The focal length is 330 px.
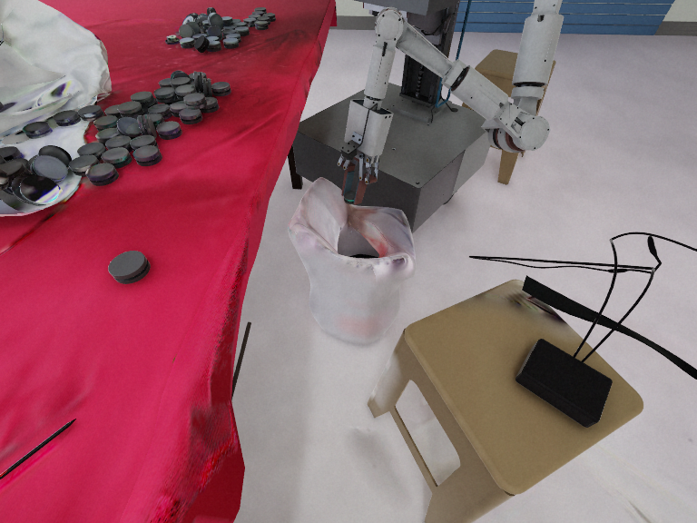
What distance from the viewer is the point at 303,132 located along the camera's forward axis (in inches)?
46.67

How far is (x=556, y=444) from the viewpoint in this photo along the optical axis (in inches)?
18.76

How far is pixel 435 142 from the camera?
1.143 m

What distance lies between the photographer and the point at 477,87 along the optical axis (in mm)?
607

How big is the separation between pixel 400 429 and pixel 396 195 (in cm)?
66.1

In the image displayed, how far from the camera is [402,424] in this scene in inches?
29.11

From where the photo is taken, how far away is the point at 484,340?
1.910 feet

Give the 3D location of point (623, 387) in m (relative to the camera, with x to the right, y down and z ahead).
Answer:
(0.437, 0.200, 0.530)

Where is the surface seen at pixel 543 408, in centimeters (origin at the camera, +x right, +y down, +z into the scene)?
(29.8, 22.4, 50.9)

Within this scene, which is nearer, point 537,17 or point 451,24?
point 537,17

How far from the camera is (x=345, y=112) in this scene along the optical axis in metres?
1.286

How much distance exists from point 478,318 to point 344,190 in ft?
1.287

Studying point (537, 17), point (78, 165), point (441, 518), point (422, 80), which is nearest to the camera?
point (78, 165)

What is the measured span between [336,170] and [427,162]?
0.314 meters

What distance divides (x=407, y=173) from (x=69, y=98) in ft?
2.616

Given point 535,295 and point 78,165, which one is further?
point 535,295

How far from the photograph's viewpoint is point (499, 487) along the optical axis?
0.454 metres
